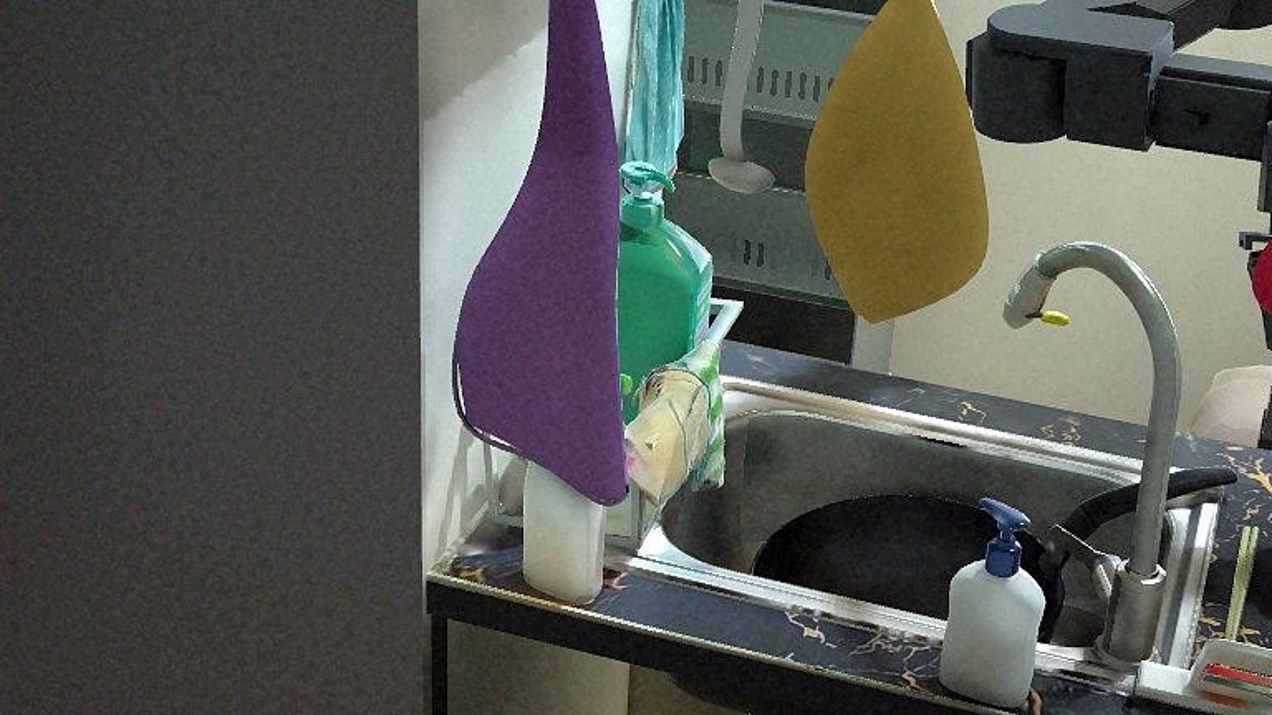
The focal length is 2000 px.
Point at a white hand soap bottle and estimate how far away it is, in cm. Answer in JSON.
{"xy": [992, 666], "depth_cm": 161.9}
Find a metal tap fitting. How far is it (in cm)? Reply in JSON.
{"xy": [1095, 560], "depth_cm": 173.8}
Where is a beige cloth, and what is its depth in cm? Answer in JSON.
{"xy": [681, 451], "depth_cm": 176.6}
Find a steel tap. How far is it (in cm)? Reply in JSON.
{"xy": [1128, 604], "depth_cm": 166.4}
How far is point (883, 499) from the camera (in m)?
2.052
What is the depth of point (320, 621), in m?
1.819
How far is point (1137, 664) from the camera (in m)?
1.685
